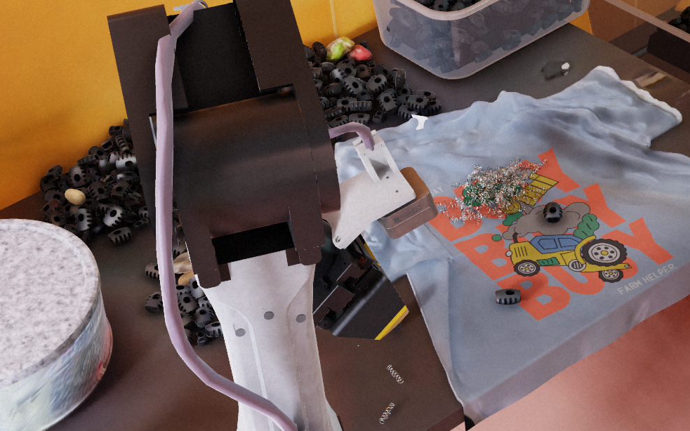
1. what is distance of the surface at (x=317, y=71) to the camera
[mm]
1360 mm
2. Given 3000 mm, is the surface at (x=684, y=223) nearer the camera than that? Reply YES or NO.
YES
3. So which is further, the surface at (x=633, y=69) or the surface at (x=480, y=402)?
The surface at (x=633, y=69)
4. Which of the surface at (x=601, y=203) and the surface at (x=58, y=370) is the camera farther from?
The surface at (x=601, y=203)
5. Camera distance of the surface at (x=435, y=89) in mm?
1354 mm
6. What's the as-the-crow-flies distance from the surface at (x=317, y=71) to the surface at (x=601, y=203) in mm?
342 mm
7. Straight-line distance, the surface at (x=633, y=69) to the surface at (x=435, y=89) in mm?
200 mm
